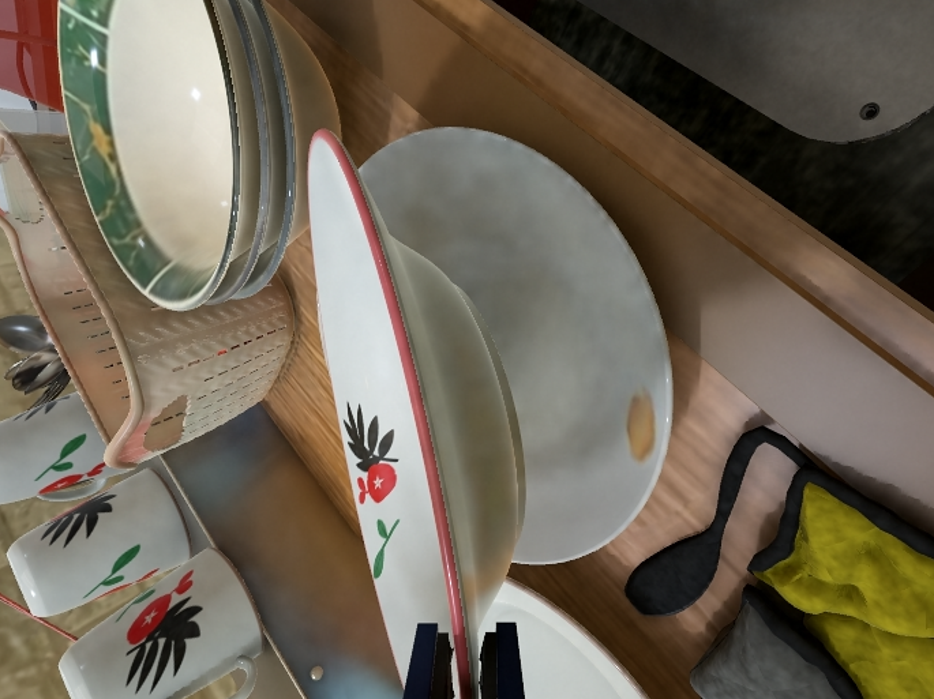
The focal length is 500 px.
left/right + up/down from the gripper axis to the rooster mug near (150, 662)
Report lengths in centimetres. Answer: Left: 19.2 centimetres / down: 18.5 centimetres
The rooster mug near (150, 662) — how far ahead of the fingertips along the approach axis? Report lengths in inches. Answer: 5.4 inches
